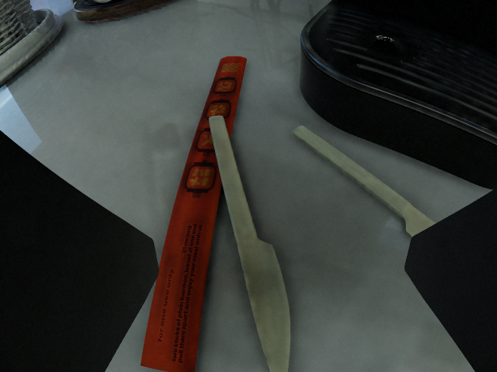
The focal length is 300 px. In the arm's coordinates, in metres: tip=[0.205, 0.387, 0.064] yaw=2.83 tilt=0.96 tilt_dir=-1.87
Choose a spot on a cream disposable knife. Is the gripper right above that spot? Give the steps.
Cream disposable knife: pixel (277, 328)
Going straight down, the gripper lands at: (279, 300)
Error right in the image ≈ -0.001 m
Error up in the image ≈ -0.013 m
Image right, in the arm's axes = (cos(yaw), sin(yaw)) = (cos(2.83), sin(2.83)) = (-0.952, 0.307)
Image up, in the arm's axes = (-sin(yaw), cos(yaw)) = (-0.307, -0.952)
Move = error right × image right + error up × image up = -0.001 × (-0.952, 0.307) + (-0.013) × (-0.307, -0.952) = (0.005, 0.012) m
New position = tip + move = (0.205, 0.387) + (0.005, 0.012) = (0.210, 0.399) m
Length of the move = √(0.005² + 0.012²) = 0.013 m
Lined up (within 0.02 m)? 0.013 < 0.02, so yes
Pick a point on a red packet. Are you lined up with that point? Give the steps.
Red packet: pixel (180, 325)
Going straight down, the gripper lands at: (279, 300)
Error right in the image ≈ -0.042 m
Error up in the image ≈ -0.013 m
Image right, in the arm's axes = (cos(yaw), sin(yaw)) = (cos(2.83), sin(2.83)) = (-0.952, 0.307)
Image up, in the arm's axes = (-sin(yaw), cos(yaw)) = (-0.307, -0.952)
Move = error right × image right + error up × image up = -0.042 × (-0.952, 0.307) + (-0.013) × (-0.307, -0.952) = (0.044, -0.001) m
New position = tip + move = (0.205, 0.387) + (0.044, -0.001) = (0.249, 0.386) m
Length of the move = √(0.044² + (-0.001)²) = 0.044 m
Lined up (within 0.02 m)? 0.044 ≥ 0.02, so no
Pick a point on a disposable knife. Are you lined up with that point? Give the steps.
Disposable knife: pixel (378, 189)
Going straight down, the gripper lands at: (279, 300)
Error right in the image ≈ 0.054 m
Error up in the image ≈ 0.055 m
Image right, in the arm's axes = (cos(yaw), sin(yaw)) = (cos(2.83), sin(2.83)) = (-0.952, 0.307)
Image up, in the arm's axes = (-sin(yaw), cos(yaw)) = (-0.307, -0.952)
Move = error right × image right + error up × image up = 0.054 × (-0.952, 0.307) + 0.055 × (-0.307, -0.952) = (-0.068, -0.036) m
New position = tip + move = (0.205, 0.387) + (-0.068, -0.036) = (0.137, 0.351) m
Length of the move = √((-0.068)² + (-0.036)²) = 0.077 m
Lined up (within 0.02 m)? 0.077 ≥ 0.02, so no
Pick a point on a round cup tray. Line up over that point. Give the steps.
Round cup tray: pixel (19, 56)
Going straight down, the gripper lands at: (279, 300)
Error right in the image ≈ -0.293 m
Error up in the image ≈ 0.229 m
Image right, in the arm's axes = (cos(yaw), sin(yaw)) = (cos(2.83), sin(2.83)) = (-0.952, 0.307)
Image up, in the arm's axes = (-sin(yaw), cos(yaw)) = (-0.307, -0.952)
Move = error right × image right + error up × image up = -0.293 × (-0.952, 0.307) + 0.229 × (-0.307, -0.952) = (0.209, -0.308) m
New position = tip + move = (0.205, 0.387) + (0.209, -0.308) = (0.414, 0.079) m
Length of the move = √(0.209² + (-0.308)²) = 0.372 m
Lined up before the move (within 0.02 m)? 0.372 ≥ 0.02, so no
